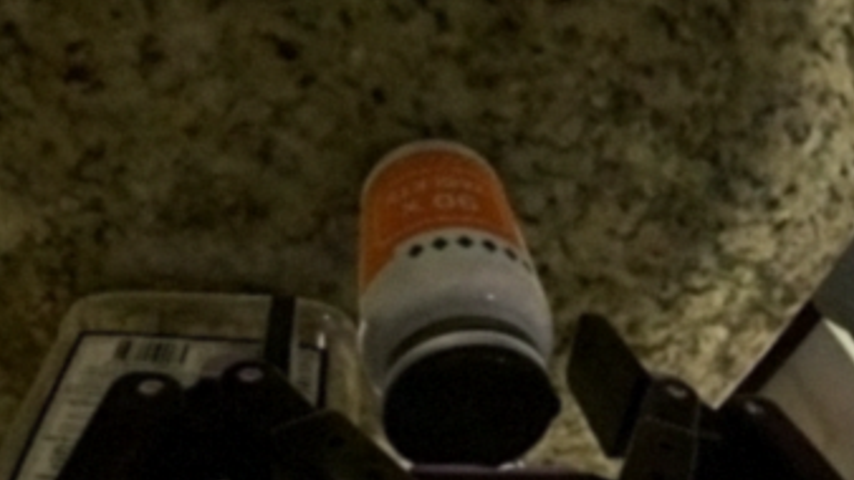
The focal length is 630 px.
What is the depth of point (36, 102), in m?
0.20
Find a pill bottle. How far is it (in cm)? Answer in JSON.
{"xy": [435, 198], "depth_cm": 16.9}
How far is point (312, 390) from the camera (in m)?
0.20
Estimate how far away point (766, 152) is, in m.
0.20
